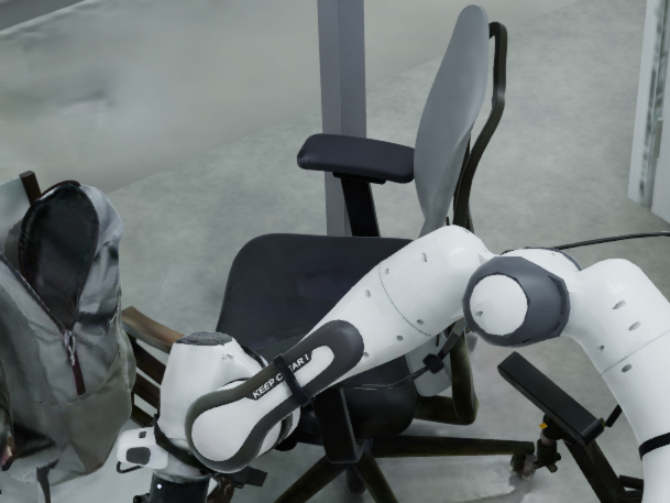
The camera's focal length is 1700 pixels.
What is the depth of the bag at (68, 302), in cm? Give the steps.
Actual span ≈ 49.3 cm
Endpoints: (68, 179), (68, 483)
Apparent span = 483 − 179 = 304 px
Distance = focal length × actual span / apparent span = 1700 × 49.3 / 304 = 275.7 cm
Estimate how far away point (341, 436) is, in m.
2.989
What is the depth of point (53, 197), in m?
2.656
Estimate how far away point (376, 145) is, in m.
3.325
